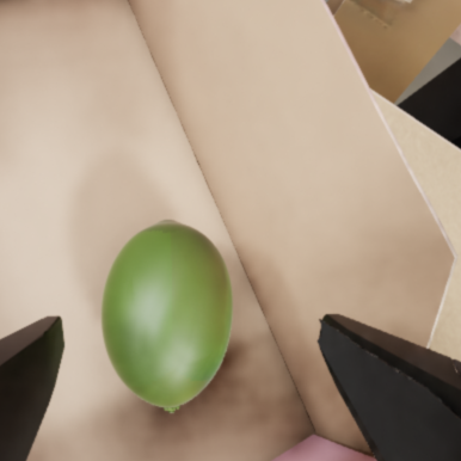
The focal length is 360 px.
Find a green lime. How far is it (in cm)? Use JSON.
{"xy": [164, 314], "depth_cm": 13.2}
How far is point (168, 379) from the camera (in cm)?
13.5
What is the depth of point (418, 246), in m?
0.111
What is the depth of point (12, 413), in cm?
7.5
